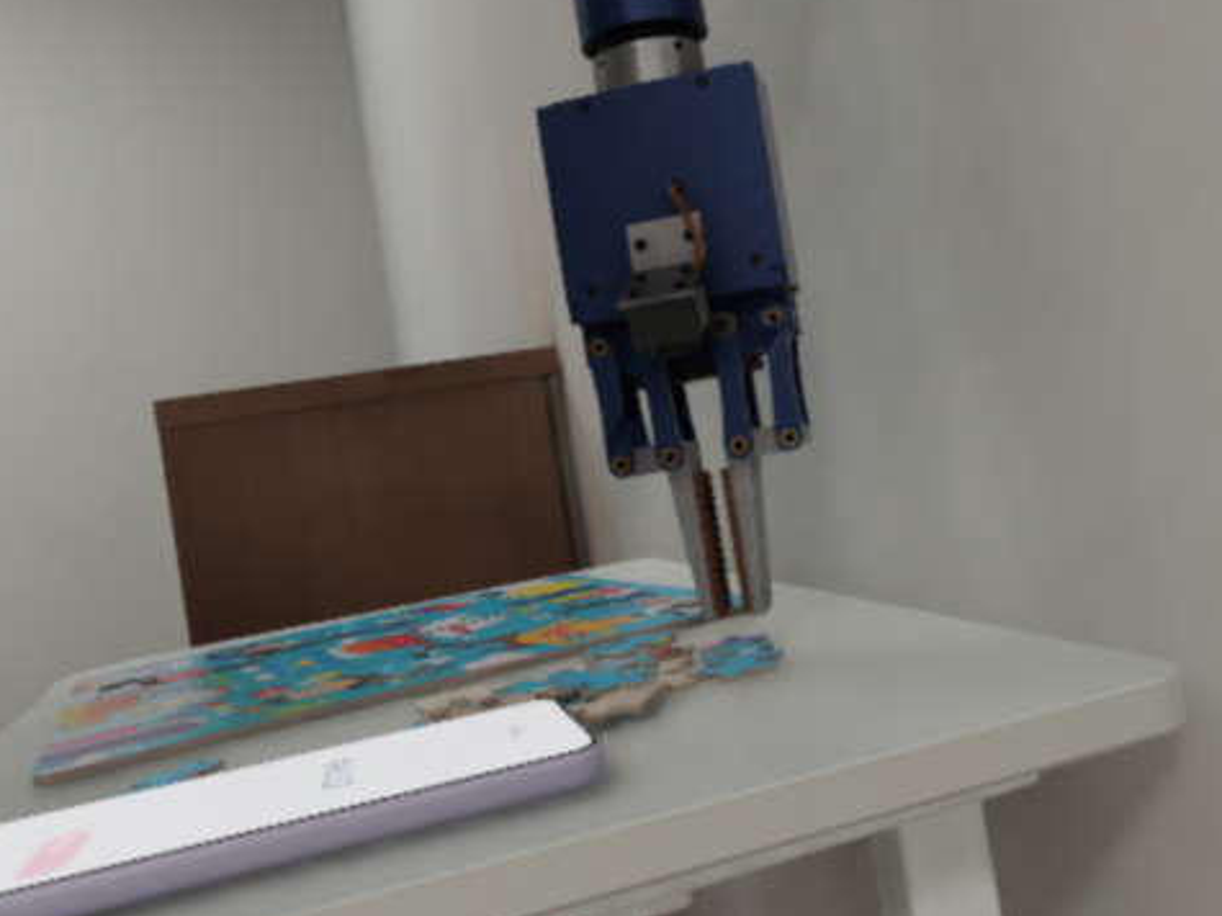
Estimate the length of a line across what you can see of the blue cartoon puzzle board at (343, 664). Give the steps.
Actual size ~ 30.2 cm
Opposite edges: (49, 736), (670, 586)
Size in pixels = sqrt((670 - 49)**2 + (736 - 586)**2) = 639 px
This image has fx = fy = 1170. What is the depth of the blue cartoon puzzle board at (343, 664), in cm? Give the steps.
Distance from the camera = focal length * actual size / size in pixels = 1170 * 30.2 / 639 = 55.3 cm
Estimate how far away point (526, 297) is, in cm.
125.7
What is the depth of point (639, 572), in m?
0.799
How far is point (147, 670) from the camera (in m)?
0.668
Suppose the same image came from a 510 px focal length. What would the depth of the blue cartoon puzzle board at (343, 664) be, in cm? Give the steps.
Distance from the camera = focal length * actual size / size in pixels = 510 * 30.2 / 639 = 24.1 cm
